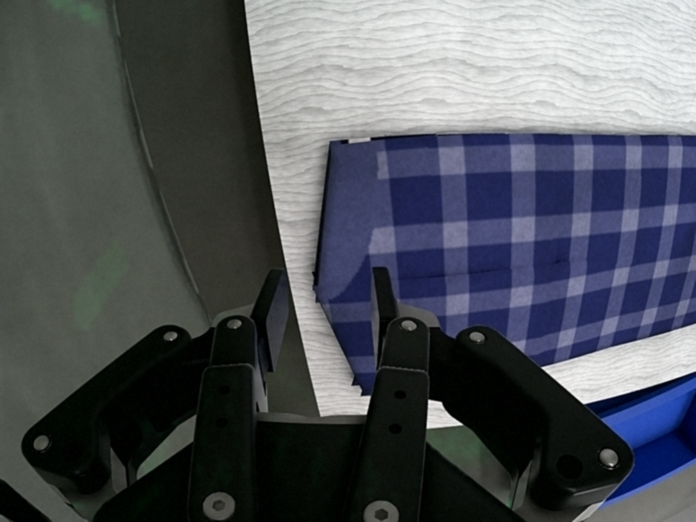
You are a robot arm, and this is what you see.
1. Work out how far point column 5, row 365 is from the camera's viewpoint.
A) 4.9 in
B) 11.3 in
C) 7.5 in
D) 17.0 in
A
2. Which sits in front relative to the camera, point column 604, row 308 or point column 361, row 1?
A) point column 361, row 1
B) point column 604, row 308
A
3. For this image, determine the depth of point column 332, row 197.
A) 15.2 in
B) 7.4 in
B
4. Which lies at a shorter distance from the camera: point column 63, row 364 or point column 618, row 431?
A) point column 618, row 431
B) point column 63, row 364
B
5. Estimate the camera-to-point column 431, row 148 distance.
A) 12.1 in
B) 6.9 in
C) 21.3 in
B
